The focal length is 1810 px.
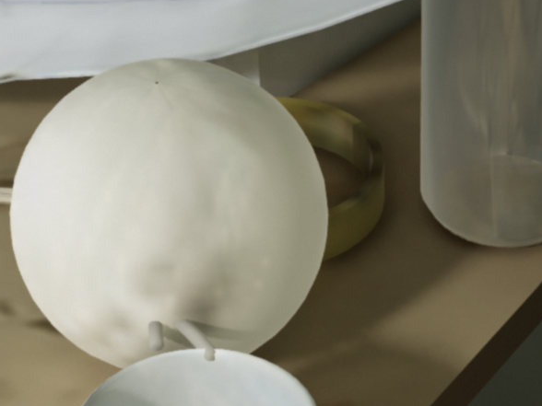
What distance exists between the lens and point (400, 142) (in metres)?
0.686

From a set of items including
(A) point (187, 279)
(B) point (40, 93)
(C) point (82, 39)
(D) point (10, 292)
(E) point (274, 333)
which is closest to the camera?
(A) point (187, 279)

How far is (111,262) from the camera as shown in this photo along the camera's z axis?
52.2 centimetres

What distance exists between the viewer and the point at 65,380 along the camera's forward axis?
58.2 centimetres

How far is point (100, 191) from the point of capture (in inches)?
20.54

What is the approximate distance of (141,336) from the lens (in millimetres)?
533

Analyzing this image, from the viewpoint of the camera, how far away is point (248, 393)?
20.57 inches

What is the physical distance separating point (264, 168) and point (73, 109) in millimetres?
61

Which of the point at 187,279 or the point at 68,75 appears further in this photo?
the point at 68,75

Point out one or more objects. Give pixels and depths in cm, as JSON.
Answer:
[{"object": "white ball", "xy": [124, 196], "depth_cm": 51.9}]

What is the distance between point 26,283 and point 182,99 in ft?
0.253

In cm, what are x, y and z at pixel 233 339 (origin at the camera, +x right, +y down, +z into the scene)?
(-1.1, 4.1, 54.1)

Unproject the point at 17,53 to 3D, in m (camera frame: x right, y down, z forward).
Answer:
(-0.093, -0.055, 0.665)

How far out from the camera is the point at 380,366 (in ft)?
1.908

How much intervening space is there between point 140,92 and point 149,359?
8.0cm

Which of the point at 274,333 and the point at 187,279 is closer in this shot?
the point at 187,279

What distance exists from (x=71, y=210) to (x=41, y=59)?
14.4 cm

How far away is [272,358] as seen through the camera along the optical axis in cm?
58.7
